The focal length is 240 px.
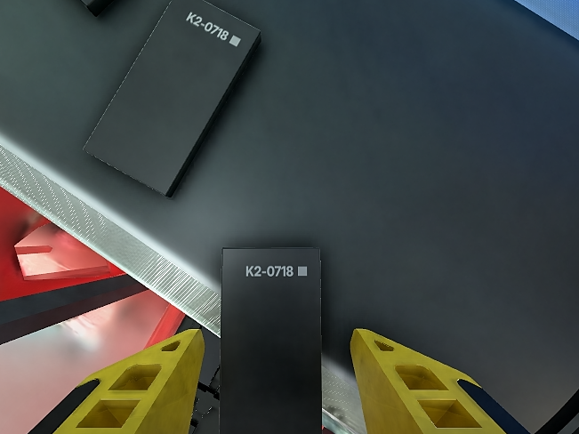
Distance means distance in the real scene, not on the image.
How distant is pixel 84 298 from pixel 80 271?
203mm

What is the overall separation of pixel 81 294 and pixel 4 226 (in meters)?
0.21

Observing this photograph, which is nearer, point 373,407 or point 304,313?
point 373,407

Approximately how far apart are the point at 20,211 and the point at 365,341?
726 mm

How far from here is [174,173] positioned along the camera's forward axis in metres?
0.11

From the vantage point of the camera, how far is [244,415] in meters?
0.10

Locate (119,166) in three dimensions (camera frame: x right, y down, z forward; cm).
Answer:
(-7.8, -2.2, 10.6)

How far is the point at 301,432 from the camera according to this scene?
3.78 inches

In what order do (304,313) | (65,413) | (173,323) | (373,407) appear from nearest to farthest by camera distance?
1. (65,413)
2. (373,407)
3. (304,313)
4. (173,323)

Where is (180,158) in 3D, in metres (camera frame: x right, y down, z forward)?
(-0.050, -0.026, 0.108)

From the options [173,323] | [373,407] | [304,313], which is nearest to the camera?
[373,407]

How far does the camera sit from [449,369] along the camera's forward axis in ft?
0.25

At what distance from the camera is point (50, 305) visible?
354 millimetres

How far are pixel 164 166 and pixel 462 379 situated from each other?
13.5cm

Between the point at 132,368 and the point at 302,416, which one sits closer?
the point at 132,368

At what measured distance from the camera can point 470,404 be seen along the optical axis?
63 millimetres

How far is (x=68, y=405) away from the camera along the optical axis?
0.06m

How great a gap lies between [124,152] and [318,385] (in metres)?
0.14

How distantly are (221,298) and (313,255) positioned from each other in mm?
45

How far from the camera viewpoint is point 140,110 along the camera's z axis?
10.9 cm

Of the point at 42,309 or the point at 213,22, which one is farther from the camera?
the point at 42,309

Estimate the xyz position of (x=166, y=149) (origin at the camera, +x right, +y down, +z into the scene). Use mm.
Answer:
(-56, -30, 108)

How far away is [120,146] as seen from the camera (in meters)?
0.11
